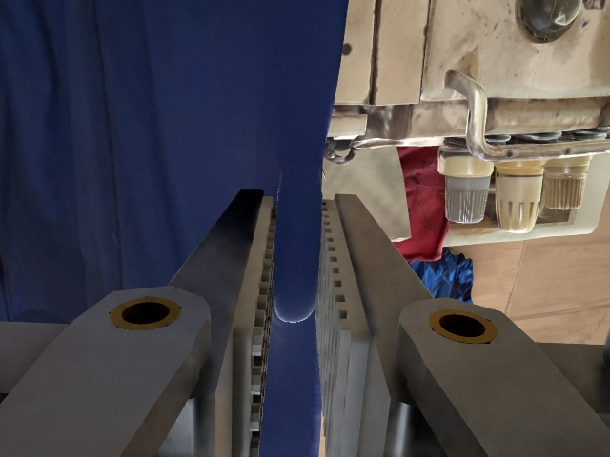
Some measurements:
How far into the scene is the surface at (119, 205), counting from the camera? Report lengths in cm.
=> 19.0 cm.
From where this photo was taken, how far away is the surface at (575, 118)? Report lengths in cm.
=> 22.3 cm.
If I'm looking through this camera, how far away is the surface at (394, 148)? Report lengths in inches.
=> 14.0 in.
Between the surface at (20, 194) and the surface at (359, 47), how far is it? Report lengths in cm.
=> 16.8 cm.
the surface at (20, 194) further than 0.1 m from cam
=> Yes.
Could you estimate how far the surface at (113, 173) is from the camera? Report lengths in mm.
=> 187 mm.
